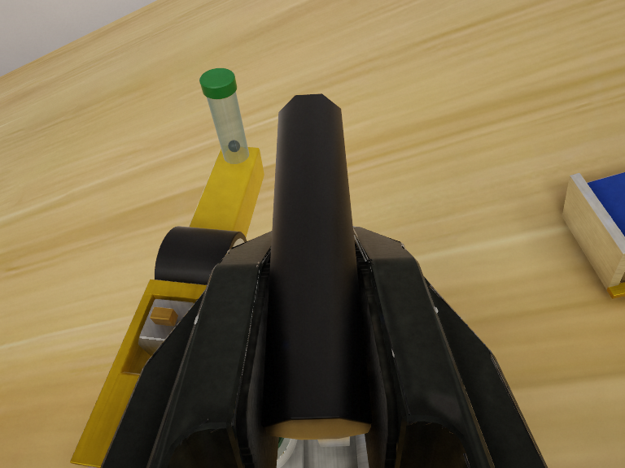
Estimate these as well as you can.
Please determine how far apart the point at (186, 101) and the handle located at (318, 354) are.
about 53.6 centimeters
What is the distance between the point at (557, 109) and the point at (229, 58), measured point to point?
about 41.8 centimeters
The point at (473, 114) and the point at (29, 358): distance?
about 43.4 centimeters
How far is the handle located at (318, 354) from me, looking through this camera?
about 4.7 centimeters
